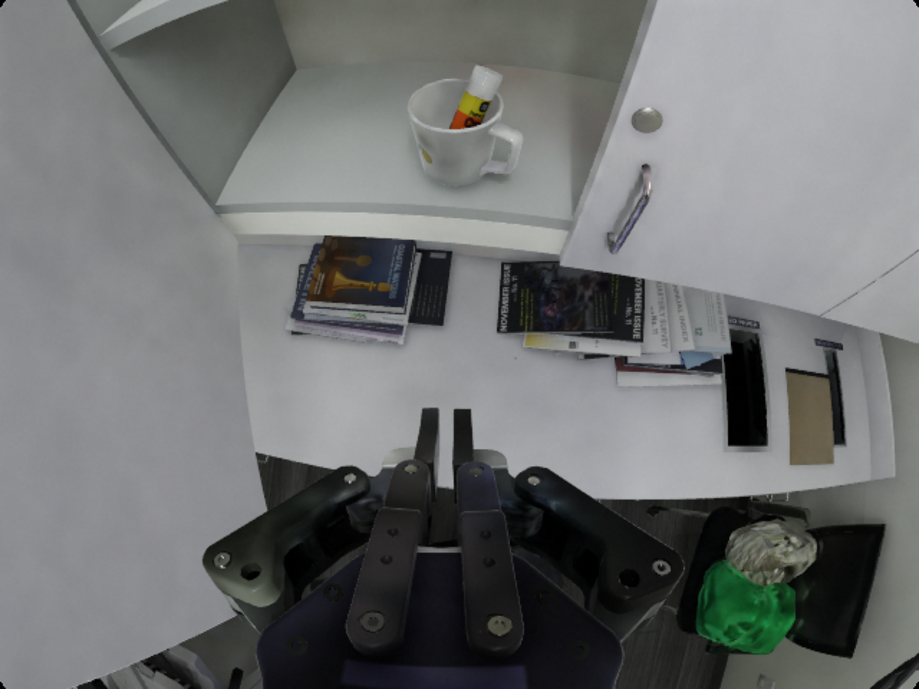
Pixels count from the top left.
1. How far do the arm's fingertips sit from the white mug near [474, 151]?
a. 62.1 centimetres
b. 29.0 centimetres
b
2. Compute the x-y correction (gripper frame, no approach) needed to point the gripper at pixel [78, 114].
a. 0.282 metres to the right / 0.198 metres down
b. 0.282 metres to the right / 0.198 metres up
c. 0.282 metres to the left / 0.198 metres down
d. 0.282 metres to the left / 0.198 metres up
d
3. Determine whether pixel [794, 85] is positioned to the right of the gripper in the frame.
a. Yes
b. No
a
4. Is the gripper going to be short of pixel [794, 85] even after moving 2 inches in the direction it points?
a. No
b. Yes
b
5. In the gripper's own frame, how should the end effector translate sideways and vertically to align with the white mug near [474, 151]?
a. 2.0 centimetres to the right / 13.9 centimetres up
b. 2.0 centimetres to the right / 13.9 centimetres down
a
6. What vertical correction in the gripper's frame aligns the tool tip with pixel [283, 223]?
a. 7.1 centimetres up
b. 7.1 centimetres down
a
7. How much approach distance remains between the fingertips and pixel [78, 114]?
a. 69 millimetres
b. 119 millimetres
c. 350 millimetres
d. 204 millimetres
a
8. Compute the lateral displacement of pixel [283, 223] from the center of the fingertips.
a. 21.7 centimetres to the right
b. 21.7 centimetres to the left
b
